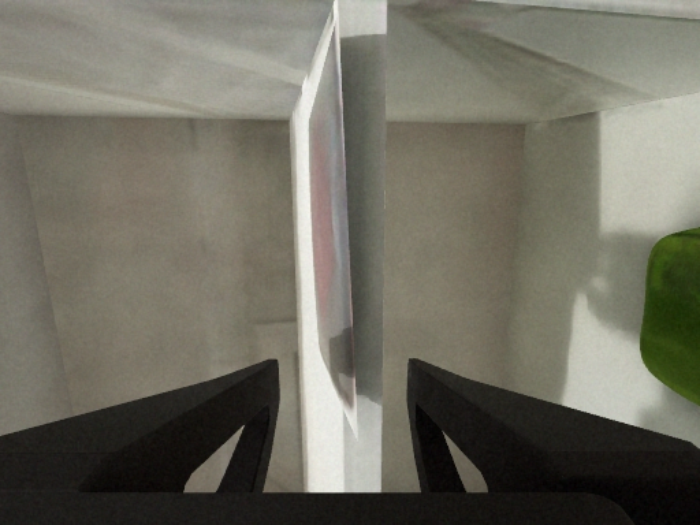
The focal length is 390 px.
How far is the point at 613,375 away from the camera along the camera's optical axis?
1.068 ft

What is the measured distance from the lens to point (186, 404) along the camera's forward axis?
6.1 cm

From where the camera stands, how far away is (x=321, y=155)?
0.398 ft

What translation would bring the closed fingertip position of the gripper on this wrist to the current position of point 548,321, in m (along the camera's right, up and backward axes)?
(0.208, -0.026, -0.283)

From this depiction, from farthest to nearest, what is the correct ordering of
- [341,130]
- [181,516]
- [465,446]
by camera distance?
[341,130] → [465,446] → [181,516]

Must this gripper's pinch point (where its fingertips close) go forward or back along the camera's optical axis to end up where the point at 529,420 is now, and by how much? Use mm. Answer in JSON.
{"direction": "back", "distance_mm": 65}

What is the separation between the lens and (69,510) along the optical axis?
34 millimetres

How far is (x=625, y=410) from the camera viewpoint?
316mm

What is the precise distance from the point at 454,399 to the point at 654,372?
27.1cm

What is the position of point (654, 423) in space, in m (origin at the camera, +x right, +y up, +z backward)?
(0.230, -0.121, -0.292)

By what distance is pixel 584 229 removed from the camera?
0.347 meters

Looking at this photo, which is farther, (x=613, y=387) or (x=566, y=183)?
(x=566, y=183)

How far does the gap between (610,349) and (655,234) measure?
0.340 feet

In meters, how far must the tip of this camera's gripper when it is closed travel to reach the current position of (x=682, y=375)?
0.241

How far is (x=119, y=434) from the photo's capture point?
46mm

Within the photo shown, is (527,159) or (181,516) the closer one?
(181,516)

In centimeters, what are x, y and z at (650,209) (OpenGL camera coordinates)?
(22.2, 3.9, -28.6)

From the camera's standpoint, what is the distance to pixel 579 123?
347 millimetres

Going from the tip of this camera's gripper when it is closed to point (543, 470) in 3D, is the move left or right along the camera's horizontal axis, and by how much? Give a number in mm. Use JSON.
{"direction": "right", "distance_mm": 22}

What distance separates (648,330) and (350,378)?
0.253 m

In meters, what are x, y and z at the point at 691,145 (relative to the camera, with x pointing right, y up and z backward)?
(0.226, 0.078, -0.256)

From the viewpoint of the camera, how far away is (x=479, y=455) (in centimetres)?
5.8

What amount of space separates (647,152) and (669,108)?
31mm

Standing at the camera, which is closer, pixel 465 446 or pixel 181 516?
pixel 181 516

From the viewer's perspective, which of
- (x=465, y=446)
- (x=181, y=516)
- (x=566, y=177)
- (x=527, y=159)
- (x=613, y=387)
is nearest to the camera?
(x=181, y=516)

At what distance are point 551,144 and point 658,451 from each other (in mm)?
404

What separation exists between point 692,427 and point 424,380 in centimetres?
29.1
